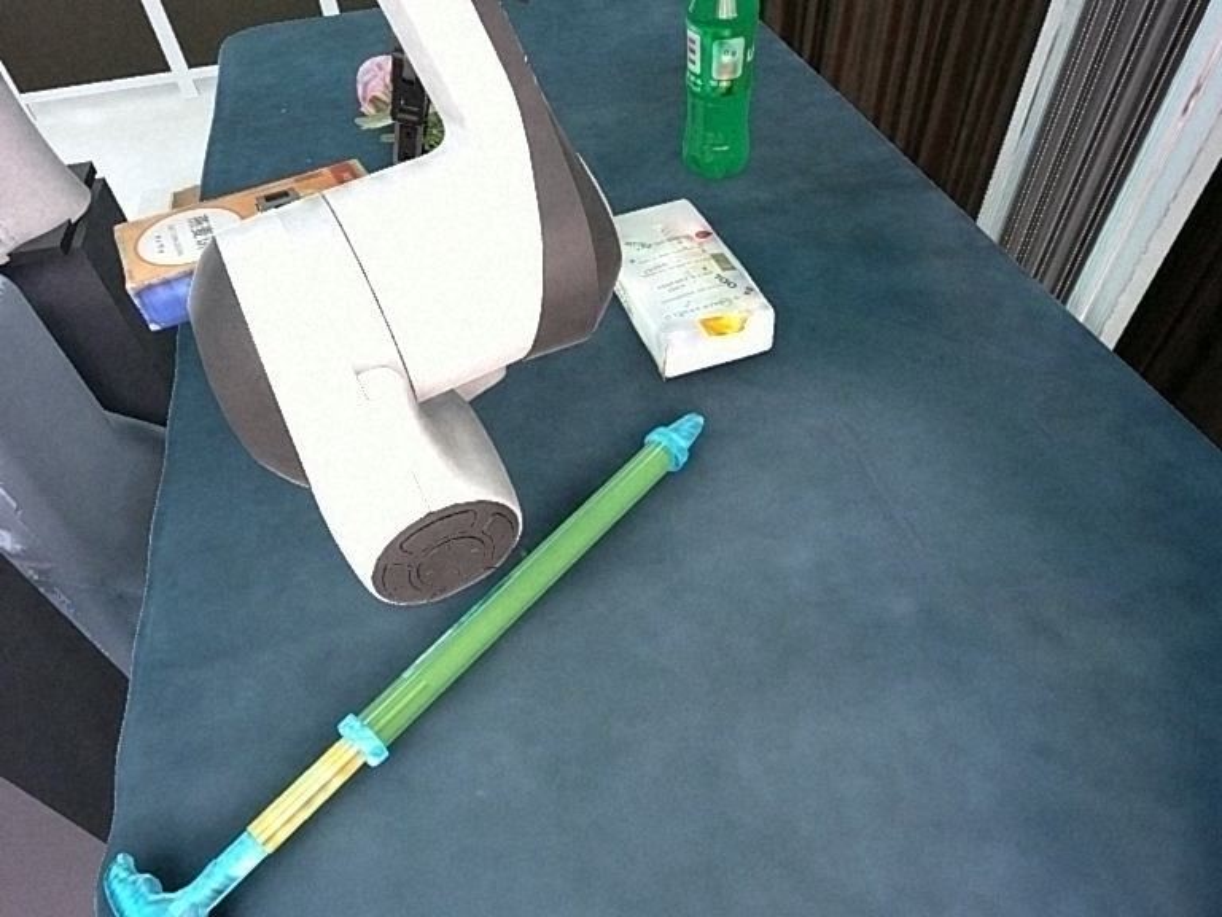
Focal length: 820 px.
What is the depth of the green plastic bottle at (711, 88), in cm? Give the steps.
True span ≈ 5.9 cm
Edges: (687, 88), (750, 90)
Apparent span = √((750 - 687)² + (90 - 88)²) = 63 px
Distance = focal length · true span / apparent span = 820 · 5.9 / 63 = 76.8 cm
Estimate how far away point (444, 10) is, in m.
0.300
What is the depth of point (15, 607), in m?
0.581
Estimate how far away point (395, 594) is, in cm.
35.7
